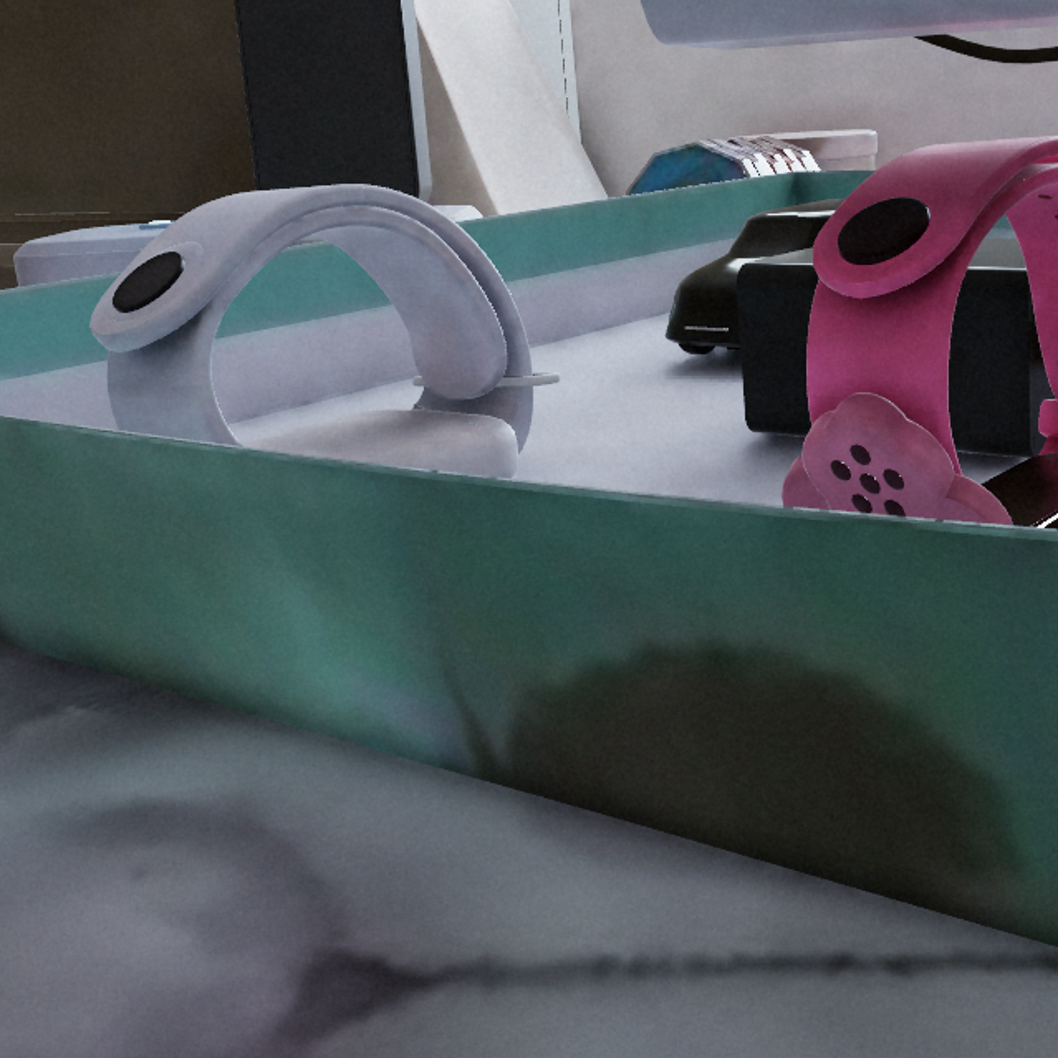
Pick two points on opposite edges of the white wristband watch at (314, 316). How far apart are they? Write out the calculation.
Actual size ~ 6.1 cm
Edge pixels: (107, 291), (527, 343)
Apparent size = sqrt((527 - 107)**2 + (343 - 291)**2) = 423 px
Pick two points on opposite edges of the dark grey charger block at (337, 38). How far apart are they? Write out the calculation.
Actual size ~ 4.8 cm
Edge pixels: (240, 48), (416, 31)
Apparent size = sqrt((416 - 240)**2 + (48 - 31)**2) = 177 px
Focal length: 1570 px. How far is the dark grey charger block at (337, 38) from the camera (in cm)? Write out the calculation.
Distance = focal length * actual size / apparent size = 1570 * 4.8 / 177 = 42.6 cm
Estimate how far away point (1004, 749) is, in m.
0.11
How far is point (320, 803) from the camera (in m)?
0.14
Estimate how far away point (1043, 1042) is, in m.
0.10
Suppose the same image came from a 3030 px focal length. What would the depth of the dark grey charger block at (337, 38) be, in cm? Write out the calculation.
Distance = focal length * actual size / apparent size = 3030 * 4.8 / 177 = 82.2 cm
